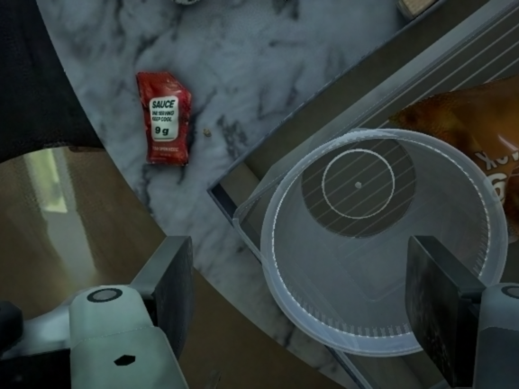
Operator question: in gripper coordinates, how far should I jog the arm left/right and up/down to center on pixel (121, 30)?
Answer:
In the gripper frame, pointing the fingers straight at pixel (121, 30) calls for a shift of 122 mm left and 90 mm up.
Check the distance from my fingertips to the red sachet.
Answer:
The Euclidean distance from the gripper fingertips to the red sachet is 255 mm.
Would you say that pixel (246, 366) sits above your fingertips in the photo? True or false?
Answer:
False.
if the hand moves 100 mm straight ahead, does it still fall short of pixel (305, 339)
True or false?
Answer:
true
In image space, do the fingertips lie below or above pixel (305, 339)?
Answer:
In the image, the fingertips are above pixel (305, 339).
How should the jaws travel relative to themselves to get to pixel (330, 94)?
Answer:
To touch pixel (330, 94), the robot must shift its gripper 32 mm right, 43 mm up and 234 mm forward.
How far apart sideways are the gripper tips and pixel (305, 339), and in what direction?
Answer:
The TCP must translate sideways to align with pixel (305, 339), by 16 mm right.
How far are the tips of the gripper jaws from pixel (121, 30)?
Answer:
The gap between the jaw tips and pixel (121, 30) is about 290 mm.
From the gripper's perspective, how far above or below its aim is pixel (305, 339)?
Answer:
The gripper's vertical error to pixel (305, 339), expressed in its own frame, is 160 mm down.
